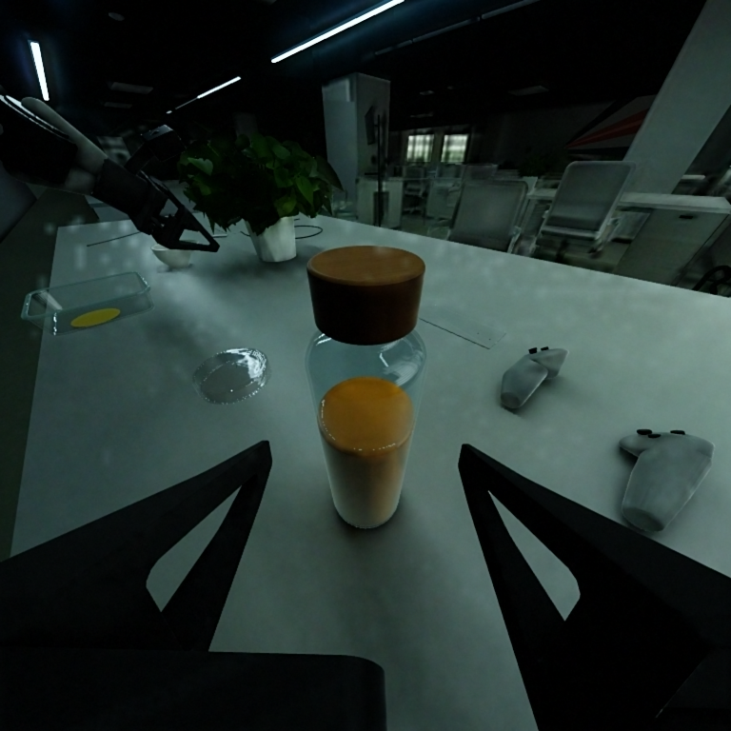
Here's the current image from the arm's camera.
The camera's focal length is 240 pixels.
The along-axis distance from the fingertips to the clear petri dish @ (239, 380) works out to 209 mm.
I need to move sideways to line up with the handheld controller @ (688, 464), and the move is 291 mm right.
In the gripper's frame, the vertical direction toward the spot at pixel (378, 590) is down.
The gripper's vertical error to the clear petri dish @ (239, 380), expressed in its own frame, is 65 mm down.
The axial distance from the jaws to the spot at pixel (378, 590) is 16 mm.
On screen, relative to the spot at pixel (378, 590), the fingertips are higher.
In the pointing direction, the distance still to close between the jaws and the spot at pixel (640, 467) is 89 mm.
